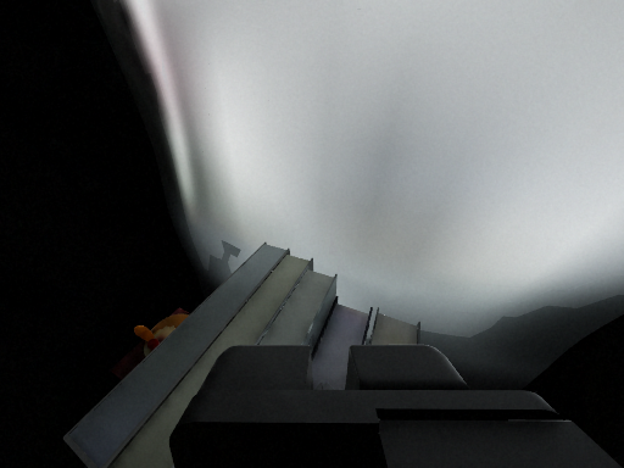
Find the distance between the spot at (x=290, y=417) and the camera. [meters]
Around 0.031 m.
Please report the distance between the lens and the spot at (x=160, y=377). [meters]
Depth: 0.128 m.
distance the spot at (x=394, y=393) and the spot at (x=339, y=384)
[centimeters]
I get 13.5 cm.
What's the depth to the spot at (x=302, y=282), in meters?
About 0.189 m from the camera.
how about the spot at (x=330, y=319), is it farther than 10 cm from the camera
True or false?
True
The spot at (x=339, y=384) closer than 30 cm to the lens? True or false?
True
